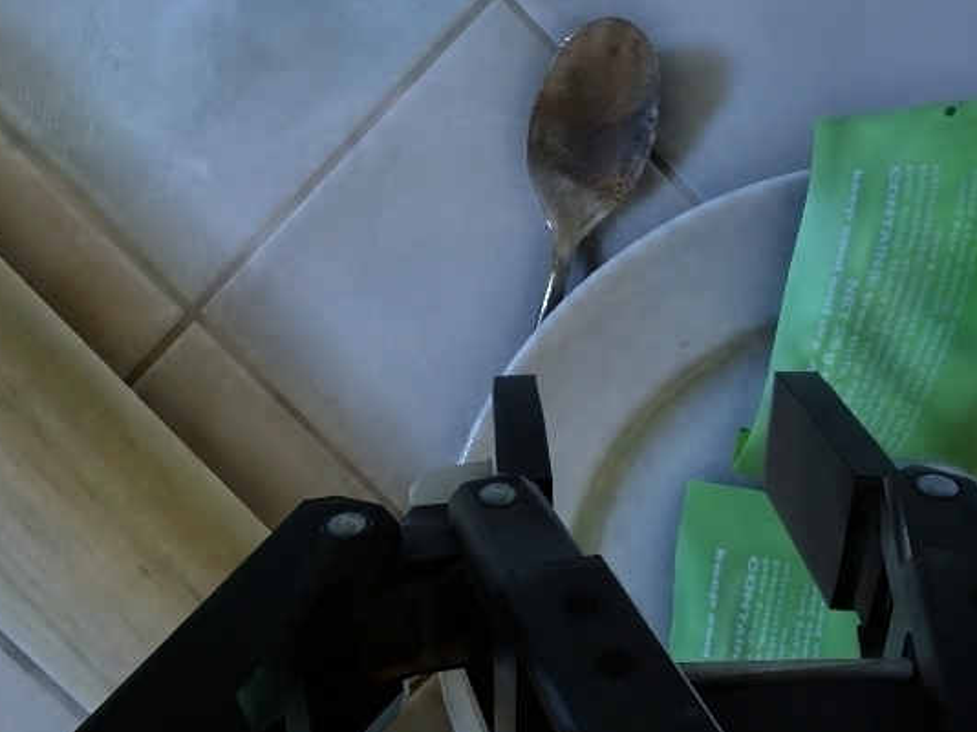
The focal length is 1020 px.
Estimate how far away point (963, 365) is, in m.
0.219
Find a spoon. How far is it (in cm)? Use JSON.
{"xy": [617, 119], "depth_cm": 24.5}
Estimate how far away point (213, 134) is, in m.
0.256
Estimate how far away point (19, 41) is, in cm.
25.4
